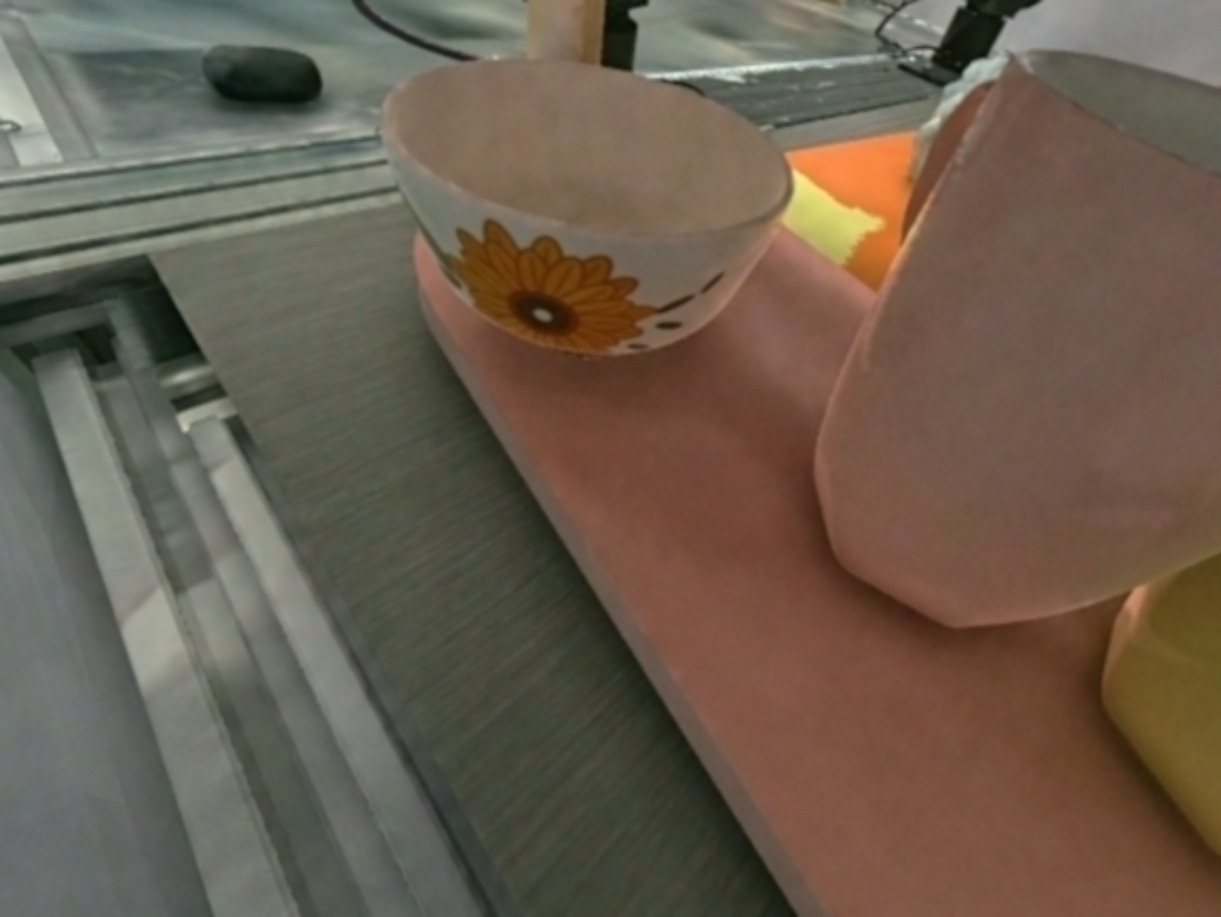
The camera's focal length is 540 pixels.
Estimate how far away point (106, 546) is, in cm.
17.9
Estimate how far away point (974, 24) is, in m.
0.658
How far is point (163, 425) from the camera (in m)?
0.211
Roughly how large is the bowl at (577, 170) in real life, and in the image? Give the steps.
Real span ≈ 9.4 cm
Edge pixels: (382, 141), (753, 265)
Span in pixels = √((753 − 382)² + (265 − 141)²) = 391 px
